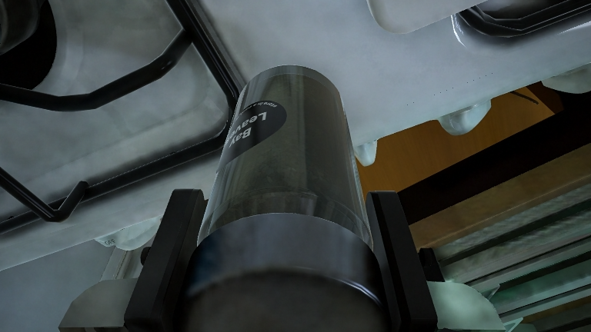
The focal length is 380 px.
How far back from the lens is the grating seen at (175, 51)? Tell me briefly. Estimated at 15.2 cm.
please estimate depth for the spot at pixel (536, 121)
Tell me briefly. Looks like 131.7 cm.
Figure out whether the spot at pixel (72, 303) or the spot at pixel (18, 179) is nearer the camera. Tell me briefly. The spot at pixel (72, 303), by the look of it.
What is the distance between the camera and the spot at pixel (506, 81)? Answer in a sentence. It's roughly 18.4 cm from the lens.
